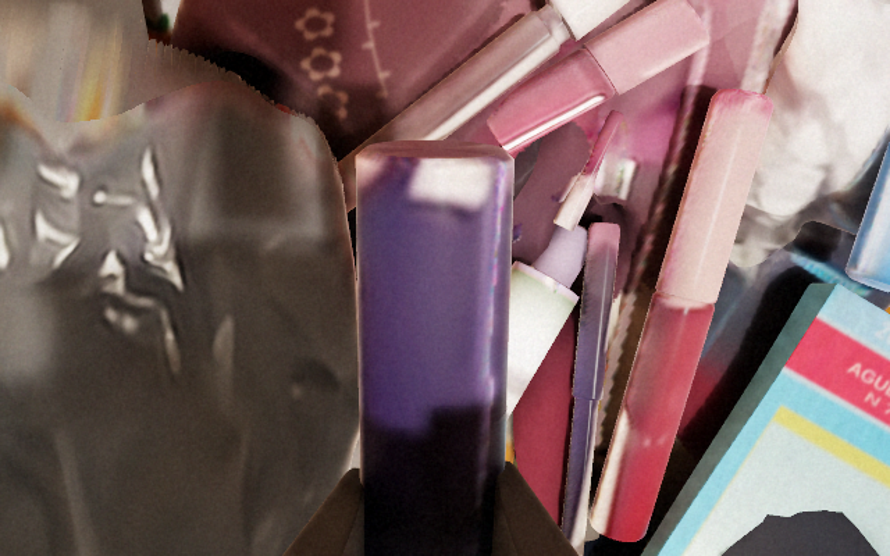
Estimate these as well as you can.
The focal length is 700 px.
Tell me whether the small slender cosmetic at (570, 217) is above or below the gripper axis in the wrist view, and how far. up: 0.005 m
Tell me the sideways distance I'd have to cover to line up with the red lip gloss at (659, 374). right: 0.060 m
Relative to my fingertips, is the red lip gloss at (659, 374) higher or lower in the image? higher
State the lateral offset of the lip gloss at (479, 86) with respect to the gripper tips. right: 0.011 m
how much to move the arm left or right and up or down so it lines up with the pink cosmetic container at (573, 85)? right: 0.037 m, up: 0.041 m
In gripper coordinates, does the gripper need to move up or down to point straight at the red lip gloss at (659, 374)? down
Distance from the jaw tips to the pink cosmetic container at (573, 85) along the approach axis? 0.109 m
